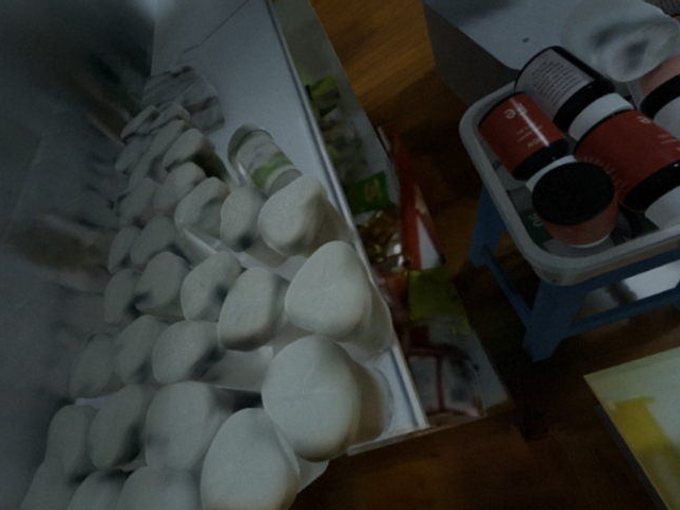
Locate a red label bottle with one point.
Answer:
(641,148)

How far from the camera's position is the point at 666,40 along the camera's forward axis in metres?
0.296

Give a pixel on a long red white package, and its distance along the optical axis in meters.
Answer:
(432, 254), 0.756 meters

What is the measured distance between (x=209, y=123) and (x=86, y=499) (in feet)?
1.358

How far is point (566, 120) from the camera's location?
34.8 centimetres

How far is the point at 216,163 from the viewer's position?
32.7 centimetres

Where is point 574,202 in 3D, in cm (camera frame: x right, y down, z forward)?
(20.2, -4.6, 29.3)

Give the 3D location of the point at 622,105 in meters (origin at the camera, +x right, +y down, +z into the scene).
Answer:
(0.261, -0.140, 0.317)

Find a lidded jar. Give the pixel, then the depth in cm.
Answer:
(336,275), 18.0 cm

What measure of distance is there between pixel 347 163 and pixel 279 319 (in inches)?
34.19

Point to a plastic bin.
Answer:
(634, 251)

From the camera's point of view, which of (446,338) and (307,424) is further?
(446,338)

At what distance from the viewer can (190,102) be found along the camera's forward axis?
18.81 inches

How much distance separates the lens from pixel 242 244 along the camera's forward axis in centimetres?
23.4

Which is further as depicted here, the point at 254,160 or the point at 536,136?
the point at 536,136

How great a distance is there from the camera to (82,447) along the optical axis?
21.6 centimetres

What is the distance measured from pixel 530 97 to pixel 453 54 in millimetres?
698

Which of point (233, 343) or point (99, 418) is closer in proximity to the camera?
point (233, 343)

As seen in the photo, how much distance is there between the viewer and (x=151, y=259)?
0.266 metres

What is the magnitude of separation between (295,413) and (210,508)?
2.56 inches

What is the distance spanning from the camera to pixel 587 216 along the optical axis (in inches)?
11.19
